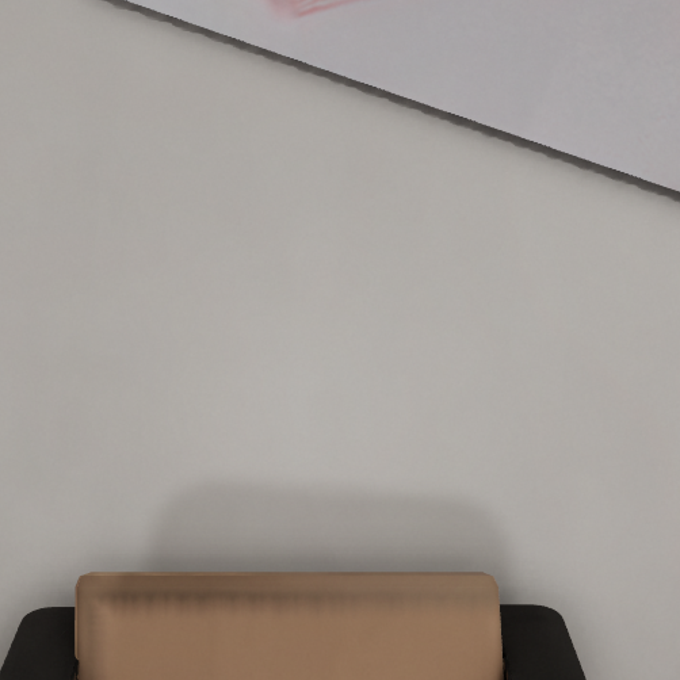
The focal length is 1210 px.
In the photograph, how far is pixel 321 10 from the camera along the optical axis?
0.175m

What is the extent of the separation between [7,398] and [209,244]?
1.37 inches

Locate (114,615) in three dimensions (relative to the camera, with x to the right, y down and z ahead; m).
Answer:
(-0.024, 0.029, 0.129)

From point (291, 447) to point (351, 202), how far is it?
0.118 feet

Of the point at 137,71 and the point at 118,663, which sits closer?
the point at 118,663

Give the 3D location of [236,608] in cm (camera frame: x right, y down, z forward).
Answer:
(-1.1, 2.8, 12.9)

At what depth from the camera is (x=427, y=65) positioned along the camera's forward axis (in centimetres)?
17.4

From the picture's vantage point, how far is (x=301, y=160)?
0.567ft

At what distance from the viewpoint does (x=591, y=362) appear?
168 mm

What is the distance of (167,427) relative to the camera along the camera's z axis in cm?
16.4

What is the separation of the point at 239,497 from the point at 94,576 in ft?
0.116

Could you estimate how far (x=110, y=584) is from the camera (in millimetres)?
129

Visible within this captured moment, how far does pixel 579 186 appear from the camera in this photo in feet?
0.568

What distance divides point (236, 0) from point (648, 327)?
0.247ft

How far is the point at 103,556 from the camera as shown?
0.160 m

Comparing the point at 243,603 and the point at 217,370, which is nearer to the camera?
the point at 243,603

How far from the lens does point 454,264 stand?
0.558 ft

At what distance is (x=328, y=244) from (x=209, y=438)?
3.2 cm

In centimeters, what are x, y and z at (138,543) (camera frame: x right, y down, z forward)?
(-2.7, 2.7, 16.1)

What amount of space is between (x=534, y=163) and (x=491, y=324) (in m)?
0.025
